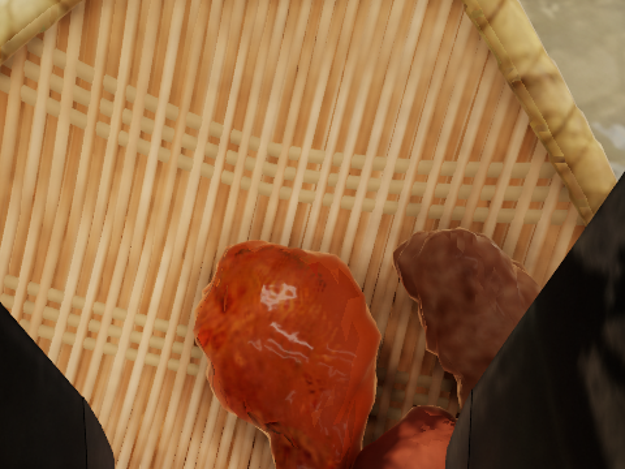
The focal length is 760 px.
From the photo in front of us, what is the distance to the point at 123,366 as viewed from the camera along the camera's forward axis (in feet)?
0.481

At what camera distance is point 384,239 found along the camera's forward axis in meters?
0.148

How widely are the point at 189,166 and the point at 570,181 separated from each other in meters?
0.070

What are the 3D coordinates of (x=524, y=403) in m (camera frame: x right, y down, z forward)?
(0.017, 0.014, 0.063)

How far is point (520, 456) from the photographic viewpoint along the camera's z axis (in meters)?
0.064

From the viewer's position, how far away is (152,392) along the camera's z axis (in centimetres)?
14.7

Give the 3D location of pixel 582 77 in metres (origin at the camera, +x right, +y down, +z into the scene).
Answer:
(0.069, -0.040, 0.196)

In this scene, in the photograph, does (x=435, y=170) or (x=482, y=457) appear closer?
(x=482, y=457)

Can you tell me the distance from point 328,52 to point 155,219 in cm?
4.6

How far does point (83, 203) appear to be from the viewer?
14.4 cm

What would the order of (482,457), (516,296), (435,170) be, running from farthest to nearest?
(435,170) → (516,296) → (482,457)

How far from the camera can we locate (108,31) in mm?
135

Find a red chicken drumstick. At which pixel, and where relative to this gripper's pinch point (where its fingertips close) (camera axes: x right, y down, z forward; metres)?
[315, 392], offset (0.006, 0.003, 0.032)

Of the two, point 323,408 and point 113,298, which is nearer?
point 323,408

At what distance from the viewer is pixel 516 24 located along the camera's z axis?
0.426ft

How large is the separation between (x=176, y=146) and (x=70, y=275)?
1.25 inches

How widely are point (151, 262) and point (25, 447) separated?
86 millimetres

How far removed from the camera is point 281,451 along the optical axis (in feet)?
0.426
